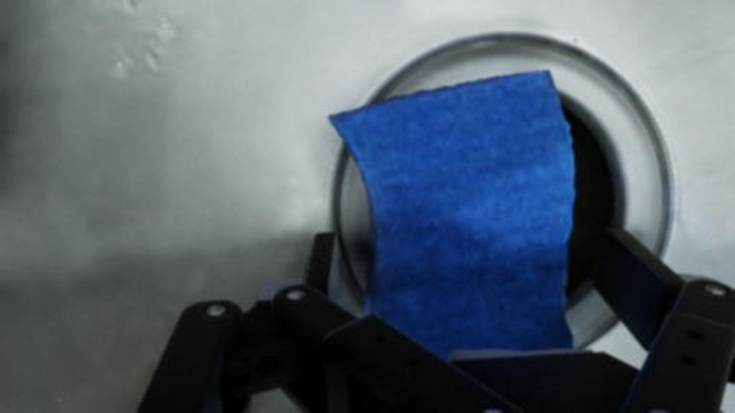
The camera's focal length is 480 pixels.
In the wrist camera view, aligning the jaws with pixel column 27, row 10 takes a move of 14 centimeters left and 8 centimeters up.
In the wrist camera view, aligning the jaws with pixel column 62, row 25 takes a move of 13 centimeters left and 7 centimeters up.
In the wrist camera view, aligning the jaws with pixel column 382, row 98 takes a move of 3 centimeters left and 5 centimeters up.
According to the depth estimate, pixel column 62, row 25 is 15 centimeters from the camera.
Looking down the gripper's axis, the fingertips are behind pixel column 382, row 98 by 1 centimeter.
